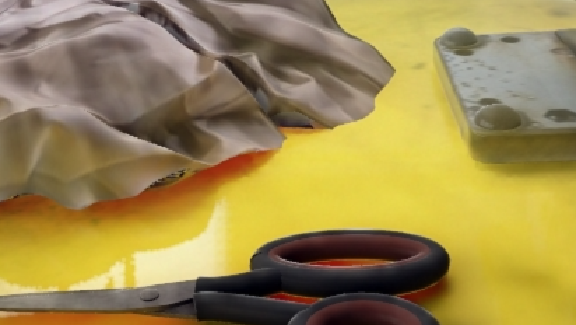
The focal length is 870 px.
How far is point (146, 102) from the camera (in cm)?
42.1
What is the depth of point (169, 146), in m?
0.426
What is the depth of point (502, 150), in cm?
39.6
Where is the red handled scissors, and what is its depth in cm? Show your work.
Pixel: (362, 286)
Edge pixels: (4, 311), (427, 311)
Apparent size = 427 - 4 = 423 px
Real size ≈ 14.9 cm
Depth = focal length * real size / apparent size = 870 * 14.9 / 423 = 30.6 cm
